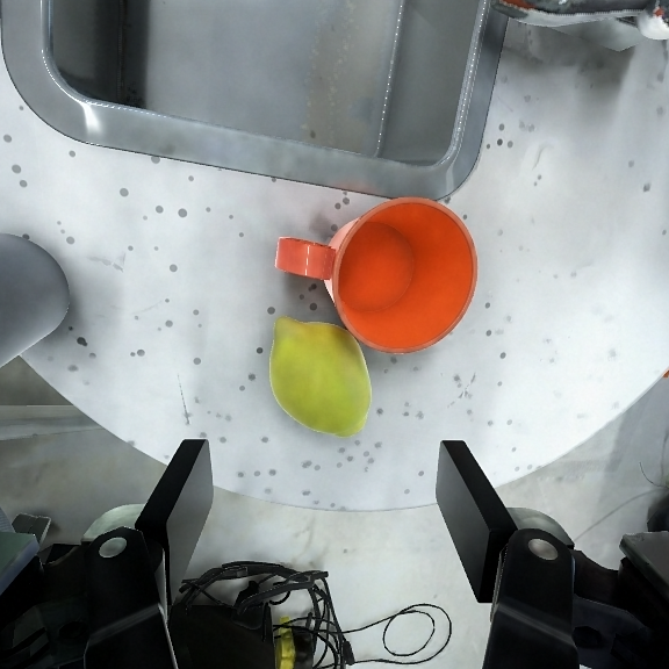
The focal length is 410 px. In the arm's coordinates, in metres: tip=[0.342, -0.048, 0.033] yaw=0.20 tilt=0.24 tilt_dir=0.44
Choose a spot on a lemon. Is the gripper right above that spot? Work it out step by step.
Lemon: at (322, 374)
Where the gripper would land: (304, 404)
Gap right in the image ≈ 0.007 m
Gap up in the image ≈ 0.013 m
Image right, in the arm's axes = (cos(yaw), sin(yaw)) = (cos(0.20), sin(0.20)) = (0.980, 0.199)
Image up, in the arm's axes = (-sin(yaw), cos(yaw)) = (-0.199, 0.980)
Move = gap right · image right + gap up · image up = 0.007 · (0.980, 0.199) + 0.013 · (-0.199, 0.980) = (0.004, 0.014) m
Goal = tip + move = (0.342, -0.048) + (0.004, 0.014) = (0.346, -0.034) m
Distance to move = √(0.004² + 0.014²) = 0.015 m
Lined up (within 0.02 m)? 0.015 < 0.02, so yes
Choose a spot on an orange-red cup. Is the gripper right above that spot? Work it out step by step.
Orange-red cup: at (421, 254)
Where the gripper would land: (304, 404)
Gap right in the image ≈ 0.059 m
Gap up in the image ≈ 0.055 m
Image right, in the arm's axes = (cos(yaw), sin(yaw)) = (cos(0.20), sin(0.20)) = (0.980, 0.199)
Image up, in the arm's axes = (-sin(yaw), cos(yaw)) = (-0.199, 0.980)
Move = gap right · image right + gap up · image up = 0.059 · (0.980, 0.199) + 0.055 · (-0.199, 0.980) = (0.047, 0.066) m
Goal = tip + move = (0.342, -0.048) + (0.047, 0.066) = (0.389, 0.018) m
Distance to move = √(0.047² + 0.066²) = 0.081 m
Lined up (within 0.02 m)? 0.081 ≥ 0.02, so no
